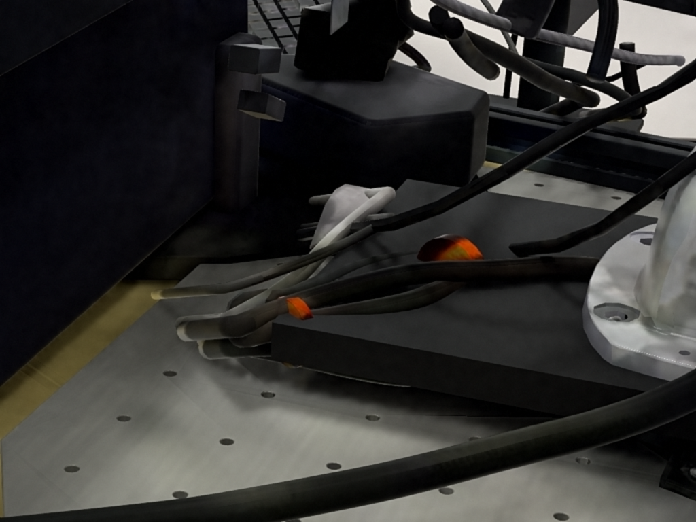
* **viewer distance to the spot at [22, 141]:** 0.586m.
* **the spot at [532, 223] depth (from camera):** 0.697m.
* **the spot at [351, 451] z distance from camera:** 0.574m.
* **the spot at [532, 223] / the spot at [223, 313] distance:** 0.157m.
